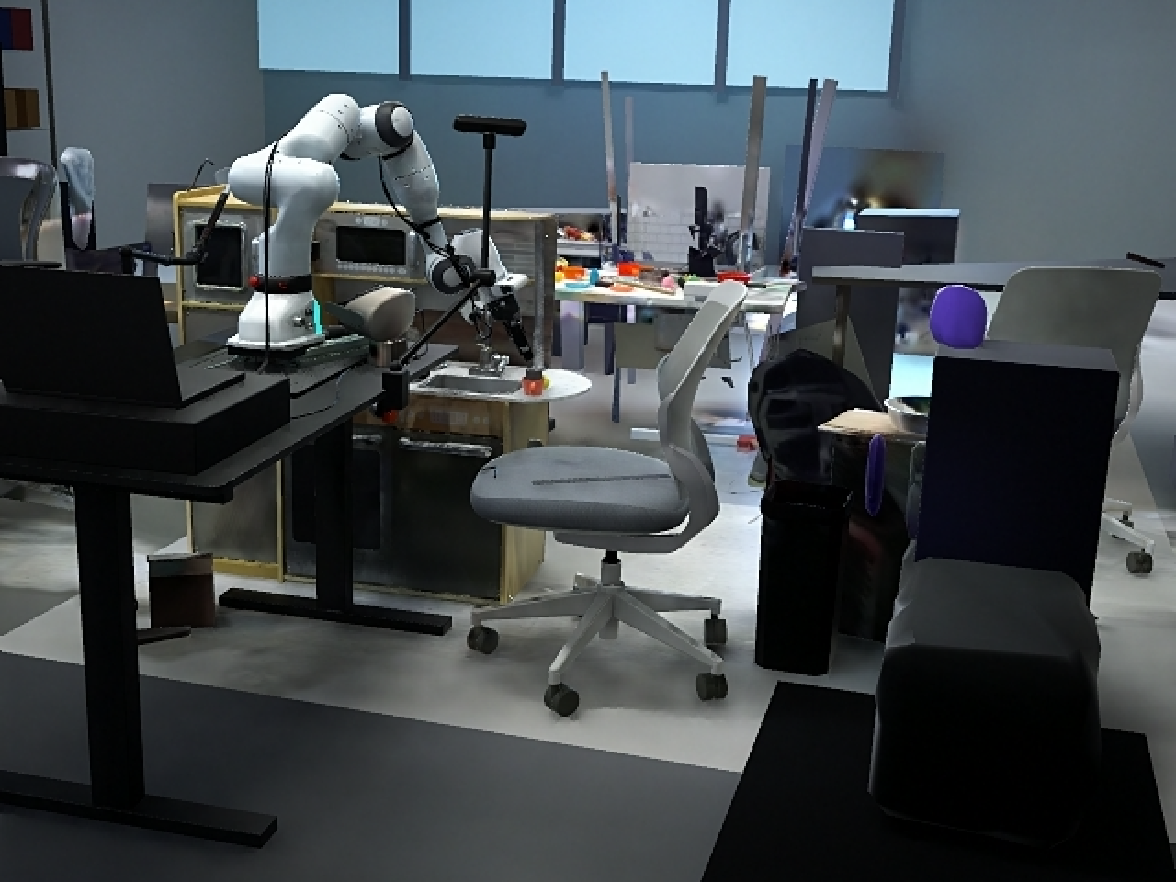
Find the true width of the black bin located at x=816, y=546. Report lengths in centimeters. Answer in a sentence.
The width of the black bin located at x=816, y=546 is 21 centimeters.
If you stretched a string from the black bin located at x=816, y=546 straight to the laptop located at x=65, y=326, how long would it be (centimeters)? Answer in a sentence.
The actual distance between the black bin located at x=816, y=546 and the laptop located at x=65, y=326 is close to 171 centimeters.
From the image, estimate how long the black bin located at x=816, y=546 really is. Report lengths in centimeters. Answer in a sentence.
The estimated length of the black bin located at x=816, y=546 is 45 centimeters.
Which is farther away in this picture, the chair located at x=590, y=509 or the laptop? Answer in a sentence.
Between the chair located at x=590, y=509 and the laptop, the one lying at greater depth is the chair.
